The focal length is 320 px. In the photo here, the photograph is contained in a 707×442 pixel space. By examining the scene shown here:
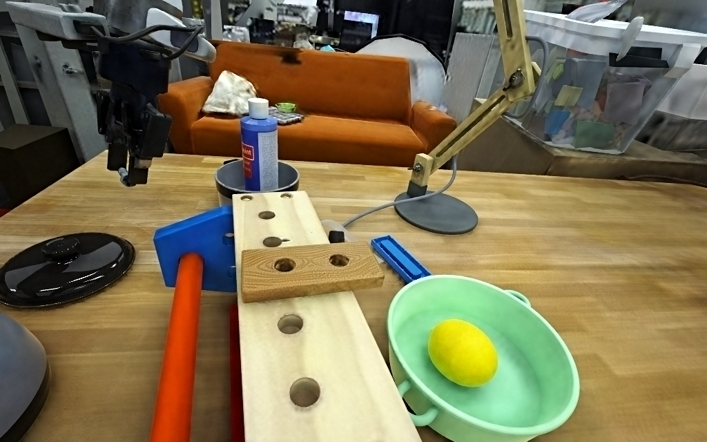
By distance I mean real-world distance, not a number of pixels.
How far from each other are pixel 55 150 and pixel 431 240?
7.169 ft

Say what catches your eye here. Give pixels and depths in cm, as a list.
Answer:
- black pot lid (27, 272): 32.5 cm
- desk lamp (513, 39): 39.9 cm
- toy lemon (451, 356): 26.7 cm
- wooden plank (307, 279): 19.6 cm
- blue bottle (257, 170): 46.4 cm

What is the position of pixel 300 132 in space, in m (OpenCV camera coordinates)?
(-0.350, -0.587, 2.109)

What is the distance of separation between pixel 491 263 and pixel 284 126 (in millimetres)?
1946

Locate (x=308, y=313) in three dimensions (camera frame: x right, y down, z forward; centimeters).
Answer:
(-2.6, 5.4, 18.7)

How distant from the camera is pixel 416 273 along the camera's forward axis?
399 mm

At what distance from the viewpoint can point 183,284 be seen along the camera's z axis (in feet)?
0.871

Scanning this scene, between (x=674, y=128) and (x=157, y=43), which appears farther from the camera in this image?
(x=674, y=128)

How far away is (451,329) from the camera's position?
0.279 meters

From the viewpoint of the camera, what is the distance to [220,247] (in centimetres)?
30.6

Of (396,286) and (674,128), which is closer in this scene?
(396,286)

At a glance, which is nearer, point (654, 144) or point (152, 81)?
point (152, 81)

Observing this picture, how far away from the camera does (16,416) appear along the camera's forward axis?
21.1cm

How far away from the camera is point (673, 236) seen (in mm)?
599

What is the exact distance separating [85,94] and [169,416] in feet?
7.235

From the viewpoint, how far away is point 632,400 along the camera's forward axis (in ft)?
0.977

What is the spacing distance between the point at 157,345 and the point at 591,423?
389 mm

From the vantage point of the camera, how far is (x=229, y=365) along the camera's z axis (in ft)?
0.926
